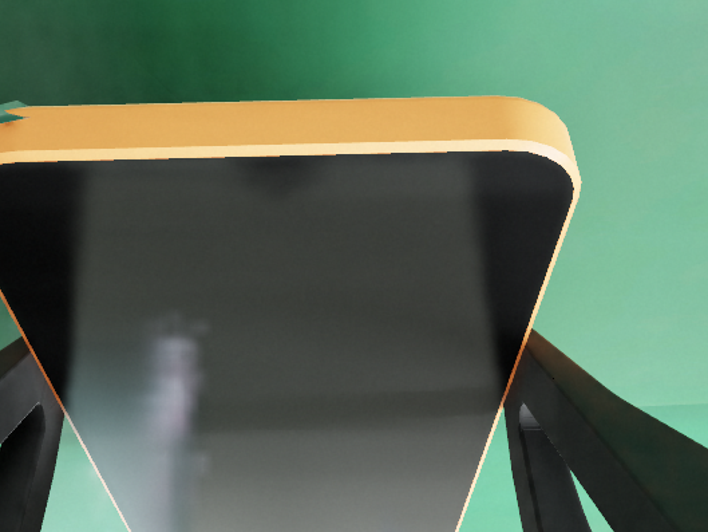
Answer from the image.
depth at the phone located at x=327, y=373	147 millimetres.
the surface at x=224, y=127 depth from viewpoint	103 millimetres.
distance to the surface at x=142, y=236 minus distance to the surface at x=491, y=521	-235 millimetres.
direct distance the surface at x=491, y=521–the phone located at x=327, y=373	225 millimetres.
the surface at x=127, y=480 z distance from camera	181 millimetres.
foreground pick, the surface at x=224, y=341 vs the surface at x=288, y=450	The surface at x=224, y=341.
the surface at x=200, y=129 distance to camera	103 millimetres.
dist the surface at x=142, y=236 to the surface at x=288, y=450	72 millimetres.
